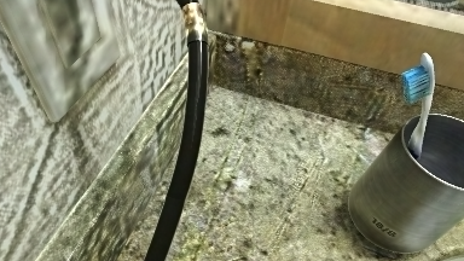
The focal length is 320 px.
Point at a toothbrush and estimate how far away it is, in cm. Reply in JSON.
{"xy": [413, 87], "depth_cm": 19.2}
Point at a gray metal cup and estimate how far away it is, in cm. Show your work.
Position in the image: (399, 202)
Edge pixels: (390, 140), (457, 224)
Size in the image = sqrt((457 - 390)^2 + (224 - 140)^2) = 107 px
True size ≈ 8.3 cm
Depth = focal length * true size / size in the image = 320 * 8.3 / 107 = 24.8 cm
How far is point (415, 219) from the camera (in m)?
0.25
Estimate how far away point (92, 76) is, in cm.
19.3
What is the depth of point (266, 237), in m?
0.31
